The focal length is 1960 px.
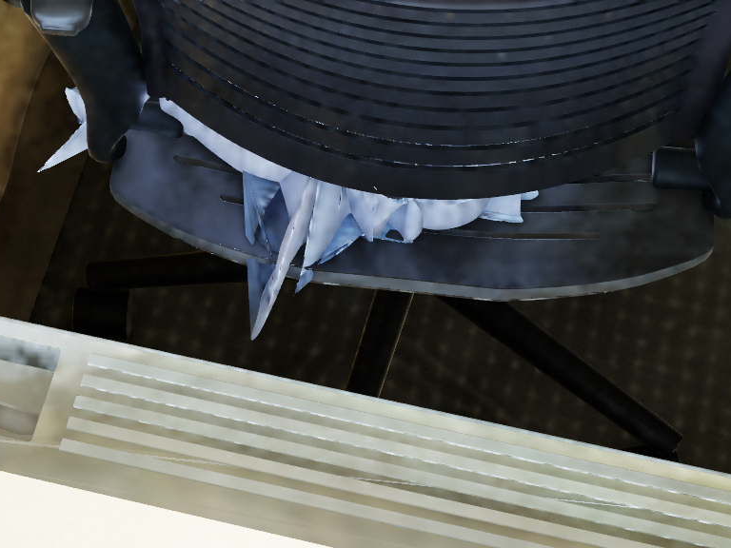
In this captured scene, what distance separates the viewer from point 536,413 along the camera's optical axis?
2023 millimetres

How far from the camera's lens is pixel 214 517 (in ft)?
4.23

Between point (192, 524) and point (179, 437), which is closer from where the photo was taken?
point (192, 524)

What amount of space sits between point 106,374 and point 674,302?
911mm

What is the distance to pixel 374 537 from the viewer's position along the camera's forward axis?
1.29m

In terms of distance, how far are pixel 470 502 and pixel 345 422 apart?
100 millimetres

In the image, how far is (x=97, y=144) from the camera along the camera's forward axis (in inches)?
61.12

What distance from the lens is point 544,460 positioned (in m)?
1.31

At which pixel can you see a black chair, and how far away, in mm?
(460, 97), 1382 mm

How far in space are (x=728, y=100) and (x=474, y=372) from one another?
66.1 centimetres

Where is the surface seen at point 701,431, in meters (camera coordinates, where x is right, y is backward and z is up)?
(0.346, -2.019, -0.162)

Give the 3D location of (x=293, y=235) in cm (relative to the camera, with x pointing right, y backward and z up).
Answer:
(-5.6, -153.1, 3.0)

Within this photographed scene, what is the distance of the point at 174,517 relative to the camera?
1.15 meters

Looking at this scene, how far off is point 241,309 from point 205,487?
0.78 meters

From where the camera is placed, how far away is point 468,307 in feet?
6.35

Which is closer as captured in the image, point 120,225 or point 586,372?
point 586,372

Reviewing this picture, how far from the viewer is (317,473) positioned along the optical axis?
1.30 m
